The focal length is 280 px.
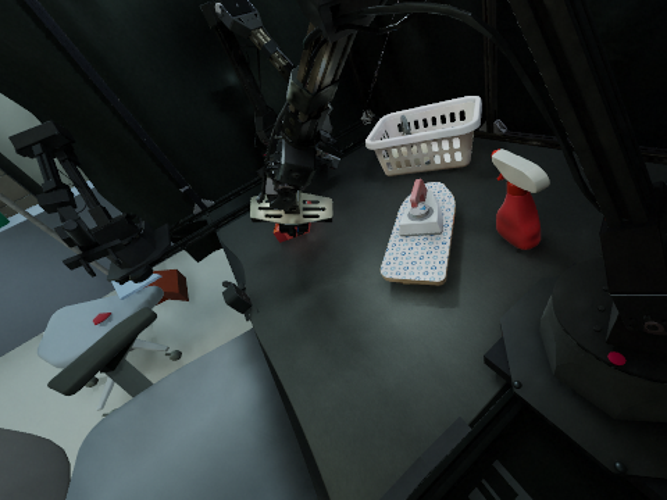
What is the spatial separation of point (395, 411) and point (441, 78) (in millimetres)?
847

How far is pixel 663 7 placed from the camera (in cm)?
34.7

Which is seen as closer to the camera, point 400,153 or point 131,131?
point 400,153

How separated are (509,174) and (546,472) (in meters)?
0.35

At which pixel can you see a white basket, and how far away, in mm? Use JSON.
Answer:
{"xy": [460, 149], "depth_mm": 613}

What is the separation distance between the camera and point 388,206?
0.66 meters

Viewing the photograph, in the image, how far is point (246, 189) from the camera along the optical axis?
1078mm

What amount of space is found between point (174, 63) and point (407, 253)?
90.1 centimetres

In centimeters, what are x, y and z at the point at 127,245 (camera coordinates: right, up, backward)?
(-54.0, 1.3, -84.8)

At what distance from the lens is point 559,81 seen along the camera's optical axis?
5.26 inches

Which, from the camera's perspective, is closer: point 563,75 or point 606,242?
point 563,75

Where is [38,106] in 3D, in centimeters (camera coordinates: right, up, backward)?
(-76.4, 38.2, -86.8)

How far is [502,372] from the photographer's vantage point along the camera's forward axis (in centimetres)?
28.3

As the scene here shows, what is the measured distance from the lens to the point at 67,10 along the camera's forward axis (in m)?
0.76

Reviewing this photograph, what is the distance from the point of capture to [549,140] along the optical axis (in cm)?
56.8

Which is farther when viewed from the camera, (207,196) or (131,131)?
(207,196)

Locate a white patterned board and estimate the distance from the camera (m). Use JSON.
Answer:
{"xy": [424, 268], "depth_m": 0.424}

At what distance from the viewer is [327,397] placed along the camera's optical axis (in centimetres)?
37.8

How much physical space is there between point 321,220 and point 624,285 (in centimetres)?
44.4
